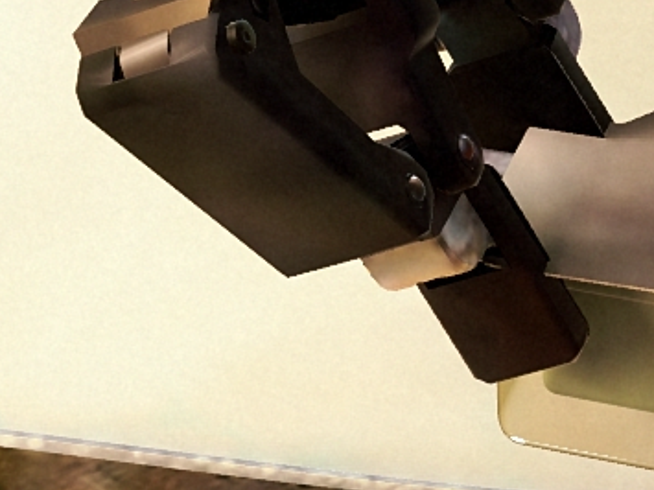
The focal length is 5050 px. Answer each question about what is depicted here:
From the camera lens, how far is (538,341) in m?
0.831

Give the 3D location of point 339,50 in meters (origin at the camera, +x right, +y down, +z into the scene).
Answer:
(0.002, -0.031, 0.804)

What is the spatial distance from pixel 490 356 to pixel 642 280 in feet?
0.099

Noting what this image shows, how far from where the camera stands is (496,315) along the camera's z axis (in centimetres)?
83.0

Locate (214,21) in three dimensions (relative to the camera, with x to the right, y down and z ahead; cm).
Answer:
(-1.7, -3.4, 76.0)

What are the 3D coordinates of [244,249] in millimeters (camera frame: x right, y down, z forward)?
(-18, 1, 1085)

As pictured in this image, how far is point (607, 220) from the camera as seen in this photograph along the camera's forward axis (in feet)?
2.742

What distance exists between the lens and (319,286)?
1089 mm

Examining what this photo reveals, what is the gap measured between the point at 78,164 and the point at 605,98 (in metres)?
0.115

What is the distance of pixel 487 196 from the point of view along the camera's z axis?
817 millimetres

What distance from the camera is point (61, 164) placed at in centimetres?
107.8

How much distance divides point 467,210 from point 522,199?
27mm

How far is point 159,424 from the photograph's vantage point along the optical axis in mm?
1113

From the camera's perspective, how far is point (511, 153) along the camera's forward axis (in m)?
0.851

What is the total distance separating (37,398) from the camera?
1112mm
